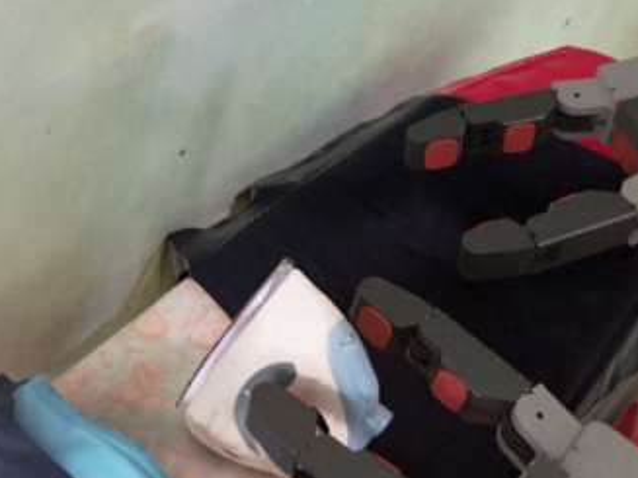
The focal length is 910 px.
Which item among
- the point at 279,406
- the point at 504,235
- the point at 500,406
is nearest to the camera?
the point at 279,406

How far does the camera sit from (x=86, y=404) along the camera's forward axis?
81.3 centimetres

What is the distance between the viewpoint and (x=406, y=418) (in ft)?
2.739

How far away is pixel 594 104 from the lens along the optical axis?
33.09 inches

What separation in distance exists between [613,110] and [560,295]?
20.5 centimetres

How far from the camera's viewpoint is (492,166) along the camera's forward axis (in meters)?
1.044

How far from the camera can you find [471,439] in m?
0.824

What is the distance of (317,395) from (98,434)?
0.198m

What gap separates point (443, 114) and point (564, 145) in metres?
0.274

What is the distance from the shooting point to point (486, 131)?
852 millimetres

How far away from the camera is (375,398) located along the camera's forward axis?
65.3cm

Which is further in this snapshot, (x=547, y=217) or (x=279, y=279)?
(x=547, y=217)

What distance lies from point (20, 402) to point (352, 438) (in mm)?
289

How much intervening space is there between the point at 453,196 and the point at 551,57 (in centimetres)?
30.4

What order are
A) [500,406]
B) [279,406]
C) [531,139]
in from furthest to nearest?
[531,139] > [500,406] > [279,406]

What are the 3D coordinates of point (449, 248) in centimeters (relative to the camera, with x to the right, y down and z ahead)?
(13.7, 1.0, 97.3)

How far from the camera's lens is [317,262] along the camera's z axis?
0.941 metres

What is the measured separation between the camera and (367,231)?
97.7 cm

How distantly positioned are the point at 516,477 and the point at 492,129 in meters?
0.310

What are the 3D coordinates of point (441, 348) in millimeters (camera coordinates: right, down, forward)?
(89, 80, 673)

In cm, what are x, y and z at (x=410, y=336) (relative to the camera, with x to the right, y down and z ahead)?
(6.9, 7.4, 69.6)

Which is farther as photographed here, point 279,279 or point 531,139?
point 531,139

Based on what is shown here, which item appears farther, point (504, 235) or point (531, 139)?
point (531, 139)
